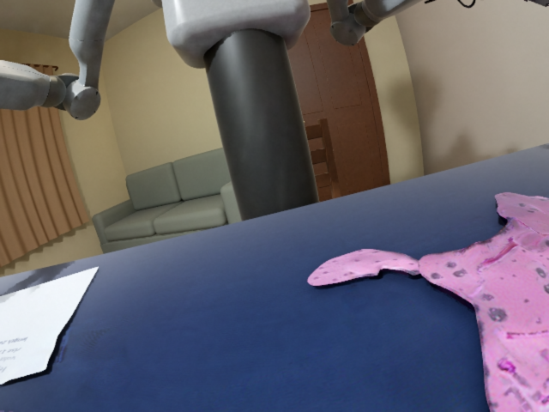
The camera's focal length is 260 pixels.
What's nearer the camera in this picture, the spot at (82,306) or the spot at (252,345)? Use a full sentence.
In the depth comparison of the spot at (82,306) and the spot at (252,345), the closer one is the spot at (252,345).

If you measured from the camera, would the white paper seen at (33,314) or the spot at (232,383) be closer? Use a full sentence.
Between the spot at (232,383) and the white paper seen at (33,314), the nearer to the camera turns out to be the spot at (232,383).

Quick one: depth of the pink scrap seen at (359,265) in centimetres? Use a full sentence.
The picture puts the pink scrap seen at (359,265) at a depth of 13.8cm.

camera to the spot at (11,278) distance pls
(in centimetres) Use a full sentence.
The spot at (11,278) lies at roughly 24.6cm from the camera.

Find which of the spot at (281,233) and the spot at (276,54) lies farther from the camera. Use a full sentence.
Between the spot at (281,233) and the spot at (276,54), the one lying at greater depth is the spot at (276,54).

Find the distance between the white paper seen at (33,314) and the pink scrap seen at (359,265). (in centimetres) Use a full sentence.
From the white paper seen at (33,314) to the pink scrap seen at (359,265) it is 26.5cm.

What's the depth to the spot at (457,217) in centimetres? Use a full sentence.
The spot at (457,217) has a depth from the camera of 16.8cm.

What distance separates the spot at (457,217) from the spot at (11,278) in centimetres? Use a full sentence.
The spot at (457,217) and the spot at (11,278) are 57.7cm apart.

